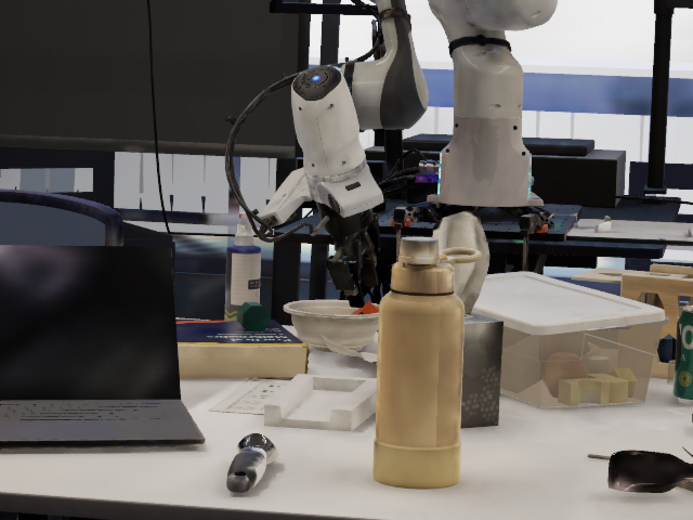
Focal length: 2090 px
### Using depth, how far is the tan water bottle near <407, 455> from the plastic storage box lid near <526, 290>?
0.7 meters

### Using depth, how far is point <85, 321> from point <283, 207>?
0.4 meters

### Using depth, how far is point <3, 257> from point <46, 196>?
1.0 meters

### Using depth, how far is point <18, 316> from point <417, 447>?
0.6 meters

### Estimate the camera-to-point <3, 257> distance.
2.6 meters

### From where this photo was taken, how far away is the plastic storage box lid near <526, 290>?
2.8 meters

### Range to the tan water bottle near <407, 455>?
2.2 meters

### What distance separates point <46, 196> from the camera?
3.6 meters

